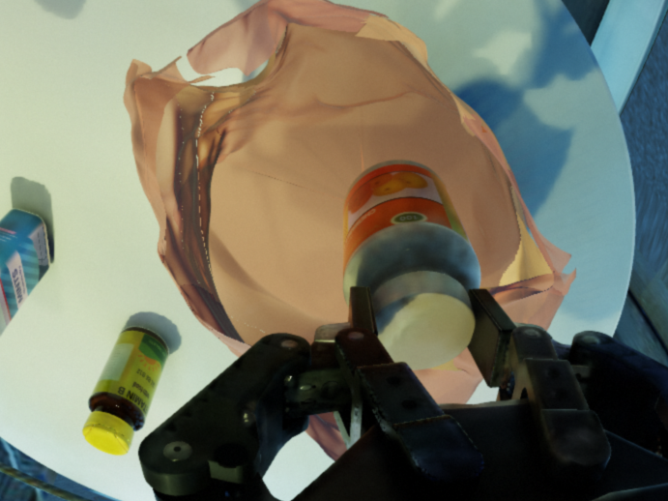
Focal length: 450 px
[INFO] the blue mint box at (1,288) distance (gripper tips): 27.3 cm
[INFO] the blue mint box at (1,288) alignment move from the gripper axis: left: 26.0 cm; down: 3.3 cm
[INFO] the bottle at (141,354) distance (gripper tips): 26.8 cm
